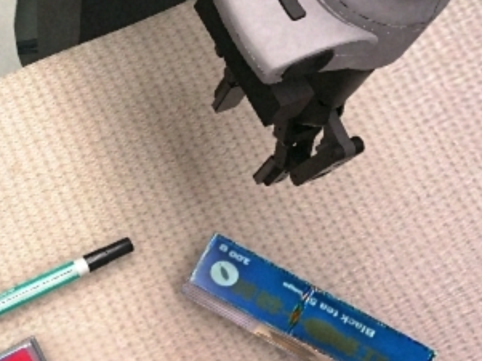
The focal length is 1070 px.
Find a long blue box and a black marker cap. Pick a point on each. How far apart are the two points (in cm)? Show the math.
Long blue box: pixel (234, 294), depth ≈ 89.0 cm
Black marker cap: pixel (122, 247), depth ≈ 93.6 cm
Gap in the image plane ≈ 9.9 cm
Depth gap = 93.6 - 89.0 = 4.6 cm
Total distance = √(gap in the image plane² + depth gap²) = √(9.9² + 4.6²) = 10.9 cm
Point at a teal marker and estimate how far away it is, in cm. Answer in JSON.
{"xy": [20, 294], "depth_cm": 91.7}
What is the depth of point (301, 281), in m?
0.896
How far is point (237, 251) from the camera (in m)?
0.902
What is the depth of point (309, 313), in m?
0.887
